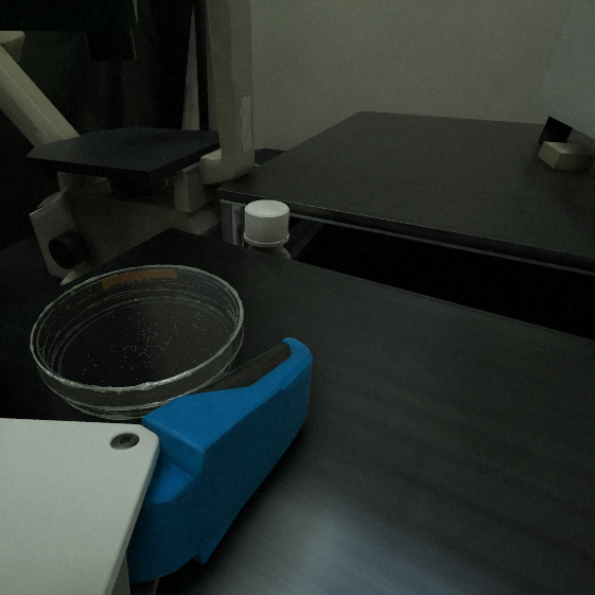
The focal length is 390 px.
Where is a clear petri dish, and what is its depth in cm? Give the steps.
Position in the image: (153, 339)
Edge pixels: (36, 366), (242, 307)
Span in the image = sqrt((242 - 36)**2 + (366 - 307)**2) = 214 px
Physical span ~ 9.5 cm
Depth = focal length * physical span / span in the image = 390 * 9.5 / 214 = 17.3 cm
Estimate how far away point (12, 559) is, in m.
0.075
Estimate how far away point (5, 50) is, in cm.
49.0
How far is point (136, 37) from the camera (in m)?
1.069
